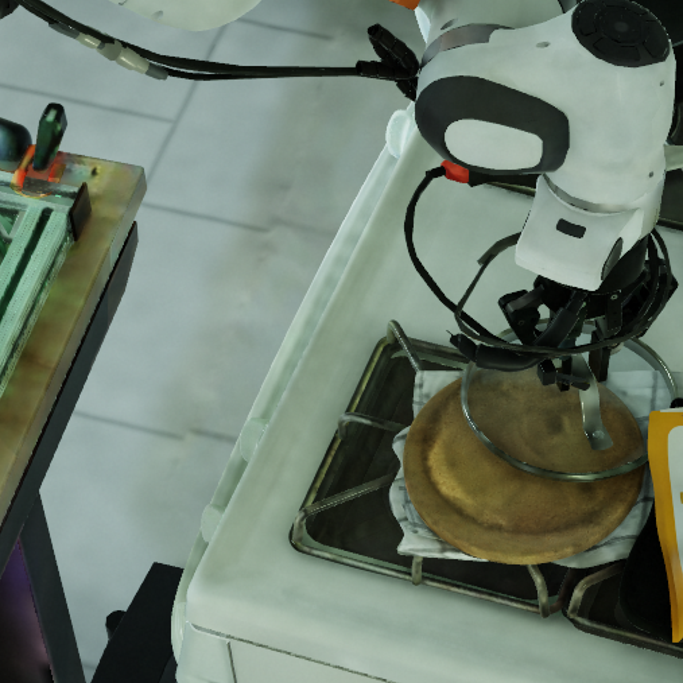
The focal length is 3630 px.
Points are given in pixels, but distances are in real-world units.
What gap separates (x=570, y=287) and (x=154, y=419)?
56.35 inches

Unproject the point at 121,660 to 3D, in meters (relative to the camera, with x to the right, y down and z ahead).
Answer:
(-0.219, 0.318, 3.628)

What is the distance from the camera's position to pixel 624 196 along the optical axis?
2.541 m

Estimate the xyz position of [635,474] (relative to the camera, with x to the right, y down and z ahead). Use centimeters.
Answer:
(21.9, 9.9, 271.5)

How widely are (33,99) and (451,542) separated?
5.701 ft

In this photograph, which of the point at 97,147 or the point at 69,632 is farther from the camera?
the point at 97,147

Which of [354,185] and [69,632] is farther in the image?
[354,185]

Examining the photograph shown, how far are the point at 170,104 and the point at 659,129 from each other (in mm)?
1837

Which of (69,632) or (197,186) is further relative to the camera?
(197,186)

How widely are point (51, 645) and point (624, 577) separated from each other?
0.771 meters

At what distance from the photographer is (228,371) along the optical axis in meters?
4.032

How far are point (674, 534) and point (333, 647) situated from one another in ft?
0.872

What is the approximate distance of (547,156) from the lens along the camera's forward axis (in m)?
2.505

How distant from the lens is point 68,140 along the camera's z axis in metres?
4.268

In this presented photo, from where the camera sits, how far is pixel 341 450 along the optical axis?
9.233ft

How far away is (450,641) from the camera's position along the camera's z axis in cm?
268.4

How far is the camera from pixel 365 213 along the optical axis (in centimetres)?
313.4

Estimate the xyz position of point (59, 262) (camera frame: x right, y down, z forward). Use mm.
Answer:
(-246, -69, 3171)

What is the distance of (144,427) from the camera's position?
3.992 meters

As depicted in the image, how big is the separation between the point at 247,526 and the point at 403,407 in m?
0.175

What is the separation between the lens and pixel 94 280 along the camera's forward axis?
317.2cm
